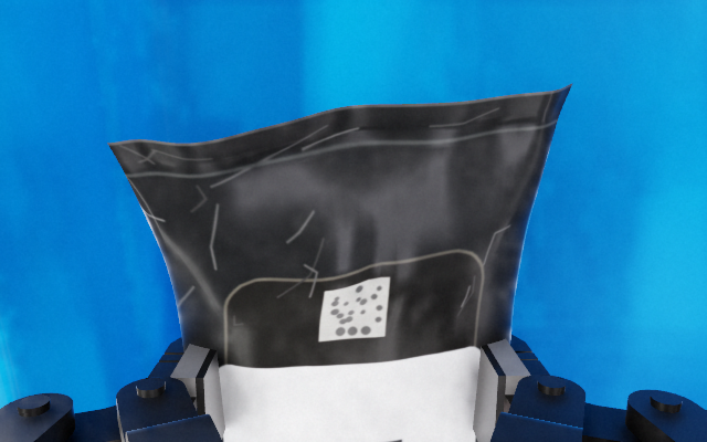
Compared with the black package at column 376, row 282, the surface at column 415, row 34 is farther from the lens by 1.8 inches.
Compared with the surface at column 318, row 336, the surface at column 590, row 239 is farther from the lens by 2.4 inches.
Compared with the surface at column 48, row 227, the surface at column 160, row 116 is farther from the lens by 1.5 inches.
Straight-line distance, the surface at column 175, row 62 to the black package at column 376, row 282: 3.7 inches.
